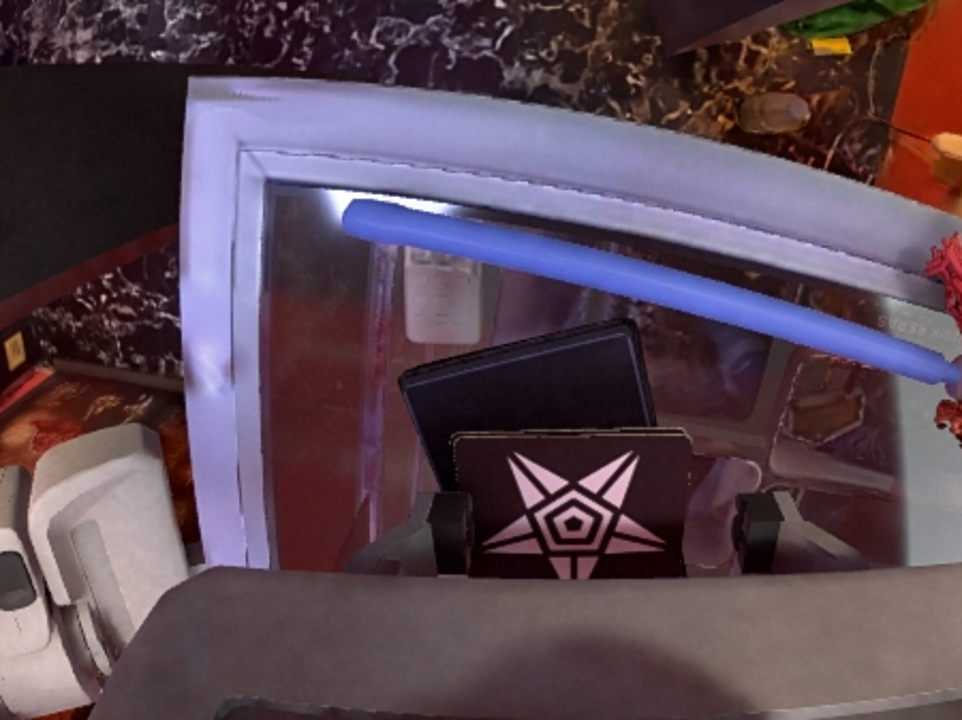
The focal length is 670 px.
For alignment with the spot at (458, 389), the direction of travel is left.
The end effector reaches the spot at (35, 84) with its fingertips after moving 0.342 m left, 0.168 m up and 0.189 m forward.
Aligning the TCP with the spot at (819, 178) requires a shift to the right.
For the jaws to point directly at the spot at (458, 389), the camera frame direction is up.
The fingertips would draw level with the spot at (819, 178) after a forward move of 0.018 m.
